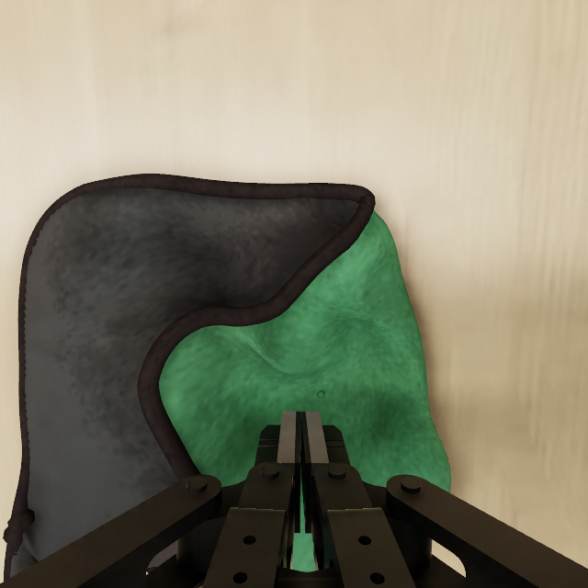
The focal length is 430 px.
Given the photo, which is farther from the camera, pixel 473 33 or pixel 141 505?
pixel 473 33

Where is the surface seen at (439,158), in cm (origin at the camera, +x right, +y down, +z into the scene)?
(6.2, -5.8, 18.3)

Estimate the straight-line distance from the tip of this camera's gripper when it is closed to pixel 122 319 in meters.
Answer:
0.085

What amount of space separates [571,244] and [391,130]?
0.308 ft

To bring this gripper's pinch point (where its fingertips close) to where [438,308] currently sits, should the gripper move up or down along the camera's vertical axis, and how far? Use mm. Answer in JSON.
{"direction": "up", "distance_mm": 47}

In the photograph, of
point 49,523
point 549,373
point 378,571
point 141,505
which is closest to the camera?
point 378,571

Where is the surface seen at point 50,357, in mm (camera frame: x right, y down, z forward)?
(-97, 25, 170)

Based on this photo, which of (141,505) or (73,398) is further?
(73,398)

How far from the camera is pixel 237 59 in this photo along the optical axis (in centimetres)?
17.7

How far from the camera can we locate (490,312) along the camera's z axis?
19.3 cm

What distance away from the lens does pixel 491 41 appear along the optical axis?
17.6cm

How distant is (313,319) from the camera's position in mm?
167

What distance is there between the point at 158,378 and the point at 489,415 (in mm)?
150

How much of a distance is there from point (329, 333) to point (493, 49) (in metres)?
0.135

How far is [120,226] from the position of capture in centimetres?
17.0

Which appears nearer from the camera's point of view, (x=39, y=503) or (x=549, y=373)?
(x=39, y=503)

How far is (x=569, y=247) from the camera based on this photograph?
0.617 ft

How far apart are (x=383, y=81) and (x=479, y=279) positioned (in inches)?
3.72

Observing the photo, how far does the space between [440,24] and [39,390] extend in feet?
0.716

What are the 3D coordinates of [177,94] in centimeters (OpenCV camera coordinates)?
(-4.9, -8.4, 18.0)

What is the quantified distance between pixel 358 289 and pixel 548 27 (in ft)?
0.441

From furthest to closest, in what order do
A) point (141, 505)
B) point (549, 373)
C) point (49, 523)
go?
point (549, 373)
point (49, 523)
point (141, 505)

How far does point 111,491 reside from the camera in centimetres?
16.5

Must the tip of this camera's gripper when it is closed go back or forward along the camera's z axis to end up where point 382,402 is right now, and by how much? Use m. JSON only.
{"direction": "forward", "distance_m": 0.043}

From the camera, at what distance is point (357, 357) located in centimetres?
18.9

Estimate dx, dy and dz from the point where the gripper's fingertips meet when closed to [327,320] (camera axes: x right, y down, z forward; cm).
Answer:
(1.1, -4.3, 1.7)

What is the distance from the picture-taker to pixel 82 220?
0.174m
